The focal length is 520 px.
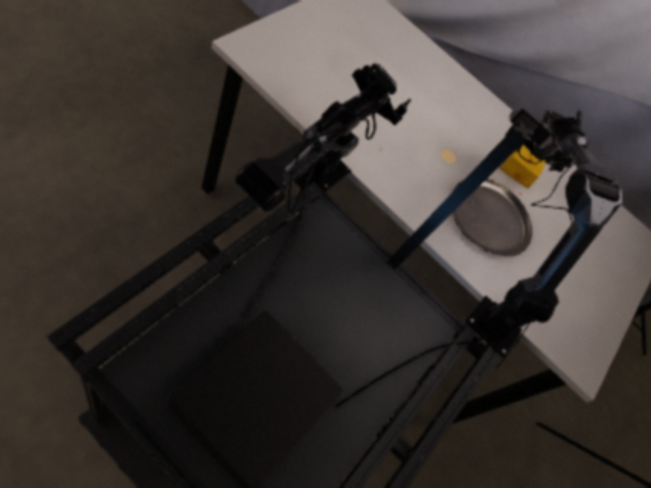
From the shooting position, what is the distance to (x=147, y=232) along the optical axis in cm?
196.1

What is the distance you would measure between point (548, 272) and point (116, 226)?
4.904 ft

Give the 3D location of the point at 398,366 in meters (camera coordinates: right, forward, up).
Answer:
(0.167, 1.195, -0.280)

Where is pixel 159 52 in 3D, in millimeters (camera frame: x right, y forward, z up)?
(-773, 2403, 889)

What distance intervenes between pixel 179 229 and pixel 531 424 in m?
1.599

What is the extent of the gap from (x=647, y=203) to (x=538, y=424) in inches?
37.16

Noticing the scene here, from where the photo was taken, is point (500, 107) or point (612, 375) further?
point (612, 375)

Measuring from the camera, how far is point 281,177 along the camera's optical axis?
108.0 centimetres

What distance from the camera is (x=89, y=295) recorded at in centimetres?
178.2

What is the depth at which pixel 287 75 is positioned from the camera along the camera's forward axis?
1.525 meters

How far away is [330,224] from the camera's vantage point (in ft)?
4.376

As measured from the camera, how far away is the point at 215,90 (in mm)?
2403

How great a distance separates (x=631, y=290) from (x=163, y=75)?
2028 millimetres

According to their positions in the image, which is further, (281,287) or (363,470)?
(281,287)

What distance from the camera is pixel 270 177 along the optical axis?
1077 mm

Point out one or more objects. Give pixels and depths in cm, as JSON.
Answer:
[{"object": "storage box", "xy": [279, 400], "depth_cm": 101.1}]

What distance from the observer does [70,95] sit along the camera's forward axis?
84.19 inches

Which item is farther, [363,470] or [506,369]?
[506,369]
